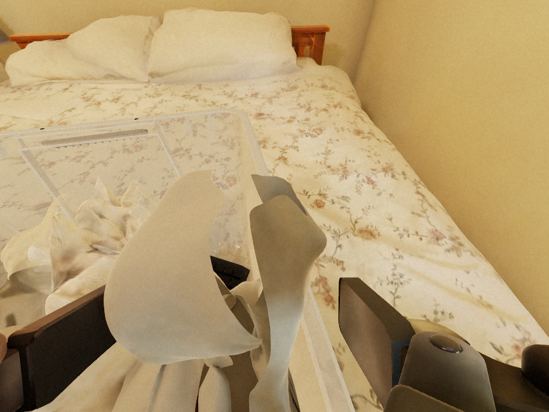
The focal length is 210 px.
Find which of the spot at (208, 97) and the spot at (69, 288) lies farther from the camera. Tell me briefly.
The spot at (208, 97), I'd say.
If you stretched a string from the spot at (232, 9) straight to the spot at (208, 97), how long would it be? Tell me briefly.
Best guess: 76.9 centimeters.
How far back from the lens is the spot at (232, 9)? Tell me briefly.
The spot at (232, 9) sits about 119.4 centimeters away.
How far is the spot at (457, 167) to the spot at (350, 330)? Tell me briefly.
Approximately 79.2 centimeters.
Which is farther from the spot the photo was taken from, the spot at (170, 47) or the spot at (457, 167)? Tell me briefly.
The spot at (170, 47), I'd say.
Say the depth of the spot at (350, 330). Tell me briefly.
Around 7.7 centimeters.
